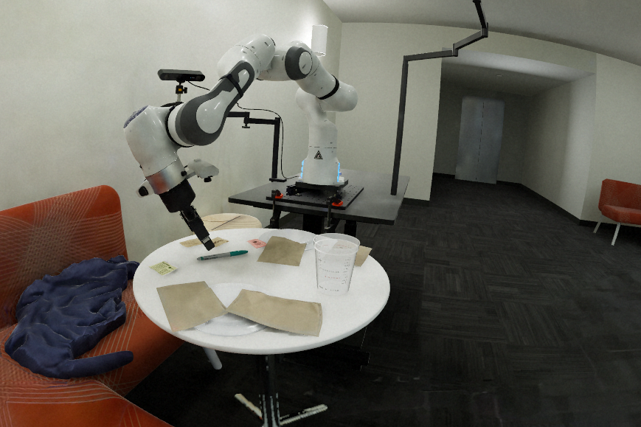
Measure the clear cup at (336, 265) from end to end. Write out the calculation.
True size ≈ 13.5 cm
Edge pixels: (336, 233), (336, 295)
Size in pixels = 295 - 233 = 62 px
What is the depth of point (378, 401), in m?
1.13
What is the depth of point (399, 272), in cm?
239.7
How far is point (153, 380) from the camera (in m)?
1.06
